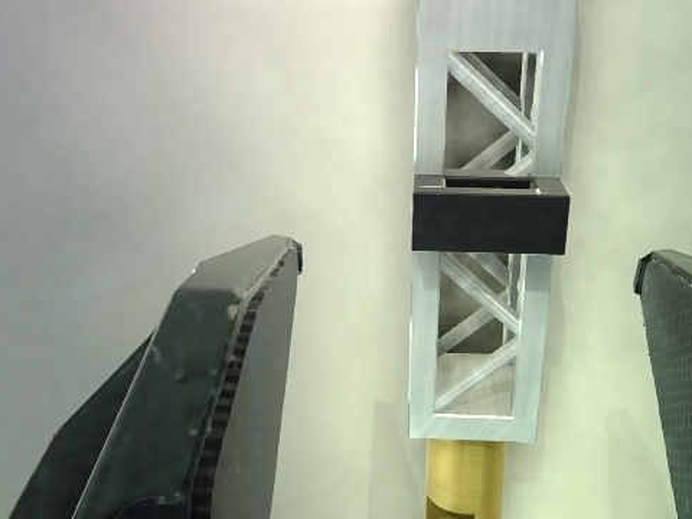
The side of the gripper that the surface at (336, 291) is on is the left.
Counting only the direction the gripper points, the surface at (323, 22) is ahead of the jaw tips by 4.8 cm.
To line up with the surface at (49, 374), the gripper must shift left.
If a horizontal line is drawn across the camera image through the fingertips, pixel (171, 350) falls below it.
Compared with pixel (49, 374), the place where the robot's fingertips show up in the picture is higher.
